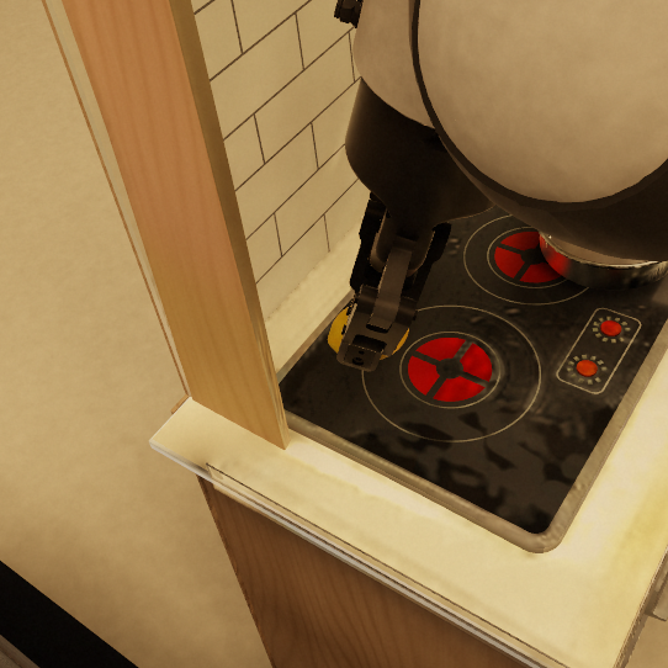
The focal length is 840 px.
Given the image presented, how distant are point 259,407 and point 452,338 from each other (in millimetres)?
139

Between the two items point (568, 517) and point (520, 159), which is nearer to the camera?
point (520, 159)

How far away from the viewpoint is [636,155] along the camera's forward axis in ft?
0.513

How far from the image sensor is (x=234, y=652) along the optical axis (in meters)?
1.119

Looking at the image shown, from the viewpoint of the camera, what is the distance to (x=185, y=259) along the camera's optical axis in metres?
0.416

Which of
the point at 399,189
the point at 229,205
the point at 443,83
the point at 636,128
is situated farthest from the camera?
the point at 229,205

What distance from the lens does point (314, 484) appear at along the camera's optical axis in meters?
0.485

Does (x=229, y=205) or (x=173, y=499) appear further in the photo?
(x=173, y=499)

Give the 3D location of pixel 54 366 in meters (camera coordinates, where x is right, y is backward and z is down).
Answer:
(-0.501, -1.492, 0.059)

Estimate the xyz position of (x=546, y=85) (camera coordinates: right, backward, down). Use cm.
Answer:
(3.9, -15.8, -4.6)

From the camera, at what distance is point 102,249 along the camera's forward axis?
1.695 meters

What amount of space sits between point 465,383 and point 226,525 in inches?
8.71

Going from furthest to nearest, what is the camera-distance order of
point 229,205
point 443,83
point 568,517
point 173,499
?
point 173,499 → point 568,517 → point 229,205 → point 443,83

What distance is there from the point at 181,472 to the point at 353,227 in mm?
788

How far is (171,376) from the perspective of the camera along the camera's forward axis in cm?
145.0

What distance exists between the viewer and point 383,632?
578 mm

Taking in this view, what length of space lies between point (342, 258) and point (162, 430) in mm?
183

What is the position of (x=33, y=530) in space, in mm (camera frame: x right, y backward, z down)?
(-457, -1271, 299)

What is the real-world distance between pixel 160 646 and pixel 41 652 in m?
0.165

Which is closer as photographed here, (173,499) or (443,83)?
(443,83)

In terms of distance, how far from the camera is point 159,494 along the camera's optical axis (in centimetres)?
129.2

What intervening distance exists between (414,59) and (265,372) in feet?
0.919

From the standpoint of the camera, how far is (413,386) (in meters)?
0.520
